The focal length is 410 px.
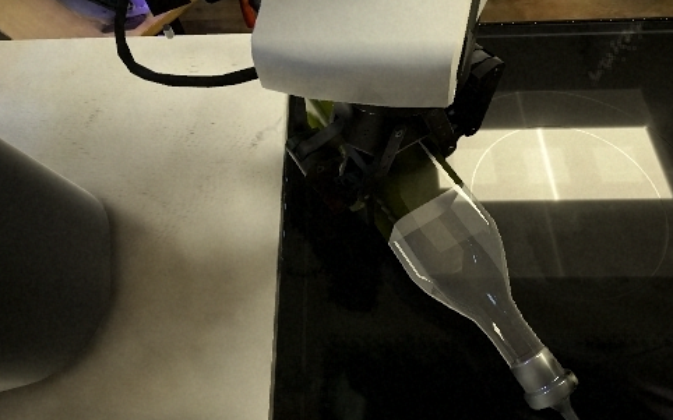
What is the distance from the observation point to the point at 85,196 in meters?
0.318

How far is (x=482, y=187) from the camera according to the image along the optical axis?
13.56 inches

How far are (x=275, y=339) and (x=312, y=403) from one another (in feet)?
0.174

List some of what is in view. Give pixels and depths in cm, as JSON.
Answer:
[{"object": "olive oil bottle", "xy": [474, 267], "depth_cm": 25.3}]

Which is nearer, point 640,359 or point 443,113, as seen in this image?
point 443,113

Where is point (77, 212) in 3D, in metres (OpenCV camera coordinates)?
(-0.186, 0.001, 0.292)

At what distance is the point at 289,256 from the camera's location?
1.074 feet

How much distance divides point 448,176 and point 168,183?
236 millimetres

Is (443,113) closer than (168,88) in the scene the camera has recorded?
Yes

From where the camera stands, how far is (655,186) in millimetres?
340

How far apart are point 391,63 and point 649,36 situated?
436 millimetres

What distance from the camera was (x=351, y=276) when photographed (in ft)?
1.050

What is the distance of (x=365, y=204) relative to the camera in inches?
11.25

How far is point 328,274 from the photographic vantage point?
32.1cm

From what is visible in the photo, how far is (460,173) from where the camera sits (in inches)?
13.77

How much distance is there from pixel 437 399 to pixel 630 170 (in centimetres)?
24.8

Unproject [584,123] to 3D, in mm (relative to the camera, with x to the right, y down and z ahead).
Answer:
(222, -78, 365)

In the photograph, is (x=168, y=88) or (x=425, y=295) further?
(x=168, y=88)
